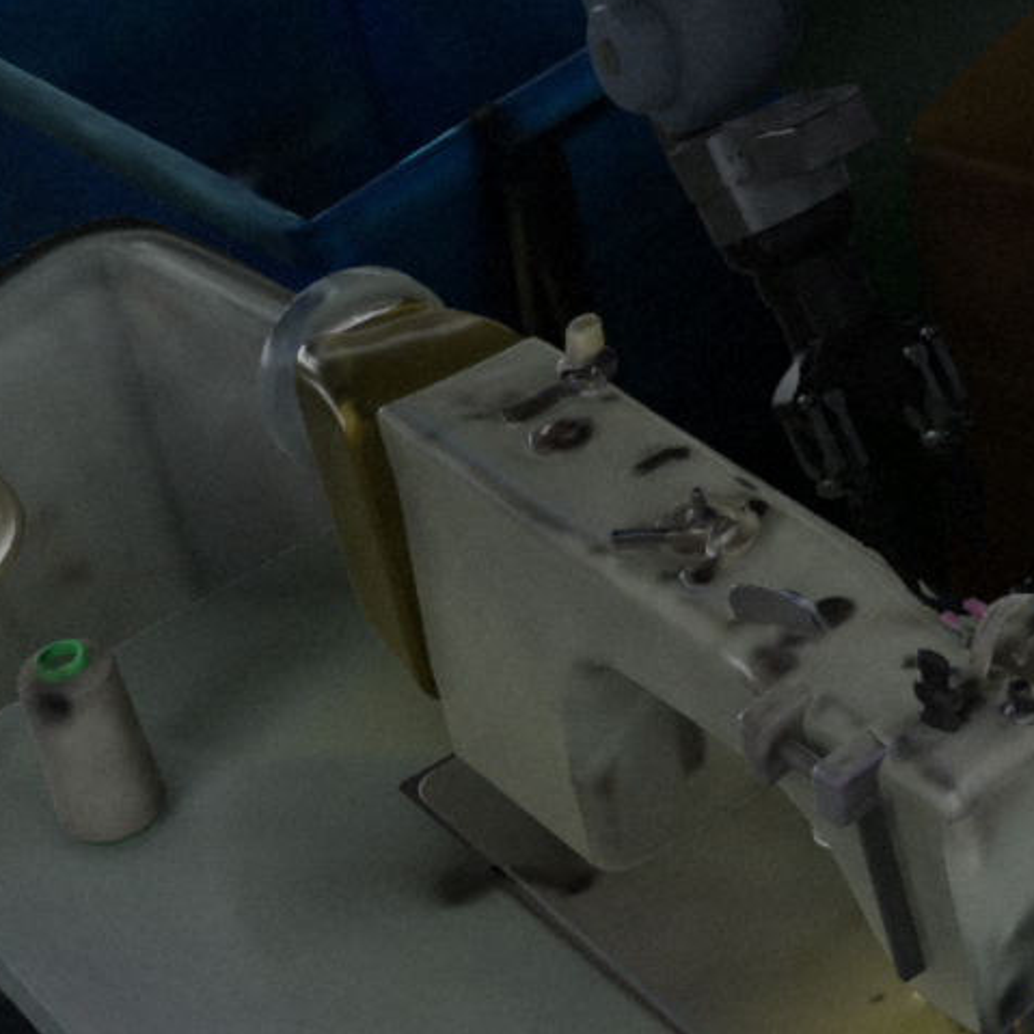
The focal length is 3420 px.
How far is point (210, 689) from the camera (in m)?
1.932
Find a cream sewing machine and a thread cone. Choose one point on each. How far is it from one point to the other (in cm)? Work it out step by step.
Cream sewing machine: pixel (704, 739), depth ~ 171.1 cm
Thread cone: pixel (121, 791), depth ~ 181.6 cm
Difference across the image ~ 30.5 cm
Depth difference = 181.6 - 171.1 = 10.5 cm
Distance = sqrt(difference across the image**2 + depth difference**2) = sqrt(30.5**2 + 10.5**2) = 32.3 cm
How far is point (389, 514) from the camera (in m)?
1.744
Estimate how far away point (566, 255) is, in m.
3.005
